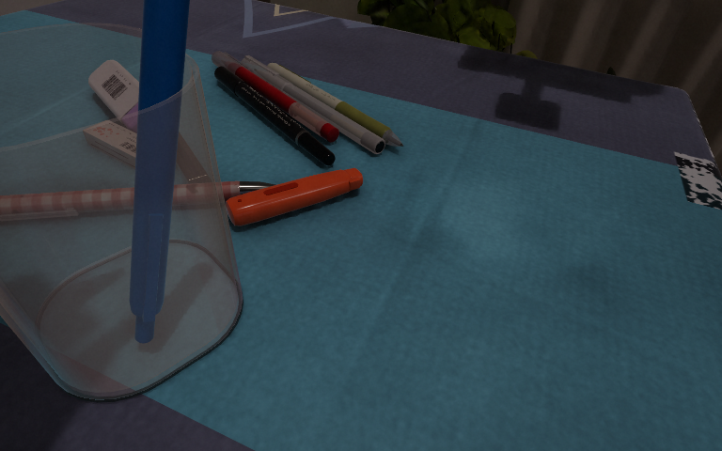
The black marker @ (268,111) nearer to the lens than the spot at (371,64)? yep
From where the camera stands, is the red gel pen @ (323,131) or the spot at (696,409) closer? the spot at (696,409)
How far apart, point to point, are the spot at (544,353) and the black marker @ (268,111)? 0.212 meters
Tell me the distance from the camera to the spot at (398,26). 0.536 meters
Would the spot at (372,175) be more than 0.18 meters from the camera in this shot? yep
